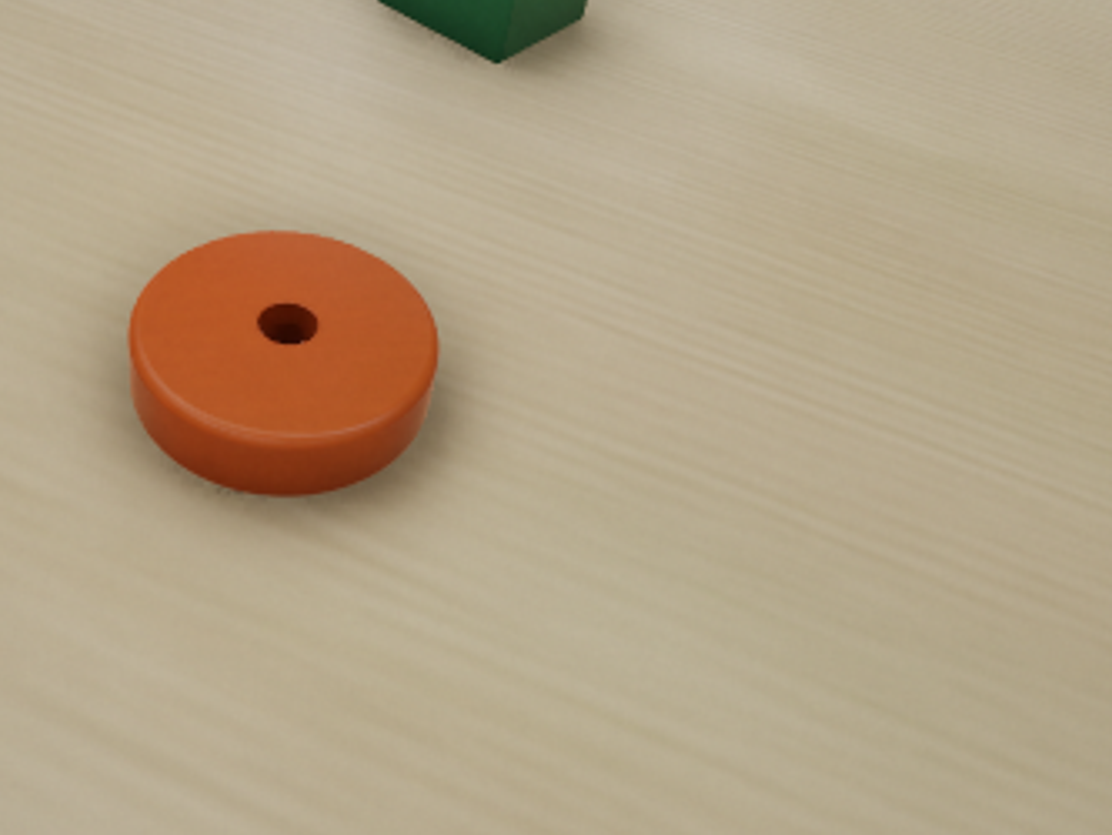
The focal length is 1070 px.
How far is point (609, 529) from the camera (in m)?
0.126
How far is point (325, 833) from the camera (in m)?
0.096
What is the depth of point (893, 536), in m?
0.132
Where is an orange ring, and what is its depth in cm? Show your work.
Pixel: (302, 392)
Endpoints: (131, 364), (437, 364)
Size in the image = 437 − 131 = 306 px
Actual size ≈ 3.5 cm
Depth = focal length × actual size / size in the image = 1070 × 3.5 / 306 = 12.2 cm
